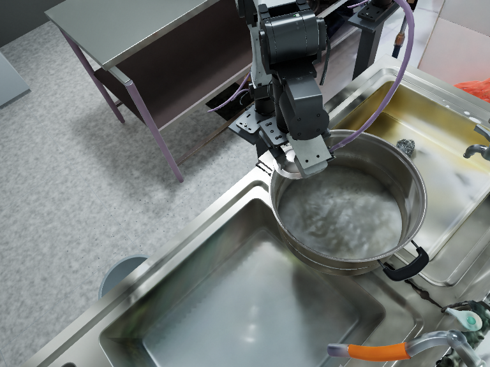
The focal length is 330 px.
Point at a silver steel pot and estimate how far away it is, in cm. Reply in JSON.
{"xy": [369, 217], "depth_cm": 79.1}
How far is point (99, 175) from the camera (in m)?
2.146
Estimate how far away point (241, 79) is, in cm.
244.5
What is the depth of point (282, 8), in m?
0.451
